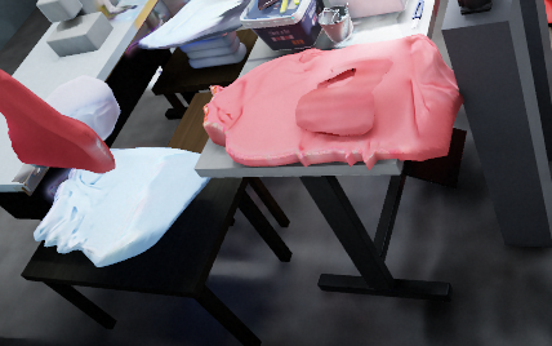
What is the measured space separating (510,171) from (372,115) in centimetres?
50.1

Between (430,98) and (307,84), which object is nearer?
(430,98)

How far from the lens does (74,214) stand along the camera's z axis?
1.804m

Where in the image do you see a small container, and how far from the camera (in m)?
(337, 30), 1.618 m

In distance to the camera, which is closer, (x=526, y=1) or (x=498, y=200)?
(x=526, y=1)

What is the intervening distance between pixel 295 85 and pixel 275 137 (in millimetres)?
162

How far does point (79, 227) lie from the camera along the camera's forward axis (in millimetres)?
1781

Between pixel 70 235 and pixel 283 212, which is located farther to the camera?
pixel 283 212

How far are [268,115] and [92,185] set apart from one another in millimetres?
719

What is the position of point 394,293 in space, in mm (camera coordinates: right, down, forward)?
(375, 383, 1908)

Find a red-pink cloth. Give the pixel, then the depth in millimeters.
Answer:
(319,115), 1409 millimeters

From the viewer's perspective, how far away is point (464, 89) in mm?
1421

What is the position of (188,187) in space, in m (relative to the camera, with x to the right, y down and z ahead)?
(-0.242, 0.041, 1.688)

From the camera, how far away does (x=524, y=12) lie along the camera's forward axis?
1596 mm

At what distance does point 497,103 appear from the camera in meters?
1.423

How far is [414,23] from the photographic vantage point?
1.551 m

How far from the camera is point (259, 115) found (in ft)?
4.945

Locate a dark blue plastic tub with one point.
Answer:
(295, 34)

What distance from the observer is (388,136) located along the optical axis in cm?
130.2

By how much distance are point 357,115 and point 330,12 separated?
0.444 metres
